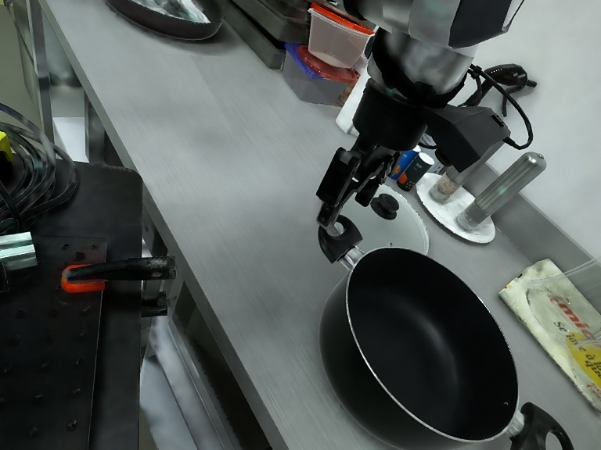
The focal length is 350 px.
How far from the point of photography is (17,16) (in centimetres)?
144.3

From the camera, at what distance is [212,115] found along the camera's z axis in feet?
2.318

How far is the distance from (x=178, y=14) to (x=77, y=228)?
76.1cm

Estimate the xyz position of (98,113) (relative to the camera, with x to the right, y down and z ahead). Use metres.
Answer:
(-0.360, -0.199, 0.619)

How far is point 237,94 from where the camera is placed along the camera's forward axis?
2.629 feet

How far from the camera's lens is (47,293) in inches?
13.22

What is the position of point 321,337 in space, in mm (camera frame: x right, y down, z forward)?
(26, 139, 429)

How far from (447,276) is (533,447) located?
0.220 m

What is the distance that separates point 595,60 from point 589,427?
69.2 cm

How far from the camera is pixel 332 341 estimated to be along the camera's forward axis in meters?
0.400

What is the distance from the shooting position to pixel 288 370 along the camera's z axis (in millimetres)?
423

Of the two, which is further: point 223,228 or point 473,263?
point 473,263

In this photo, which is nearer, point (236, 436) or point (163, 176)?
point (163, 176)

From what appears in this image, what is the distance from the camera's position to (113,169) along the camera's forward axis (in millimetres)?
480

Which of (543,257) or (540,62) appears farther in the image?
(543,257)

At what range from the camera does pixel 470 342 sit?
50.5cm

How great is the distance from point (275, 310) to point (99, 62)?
589 millimetres
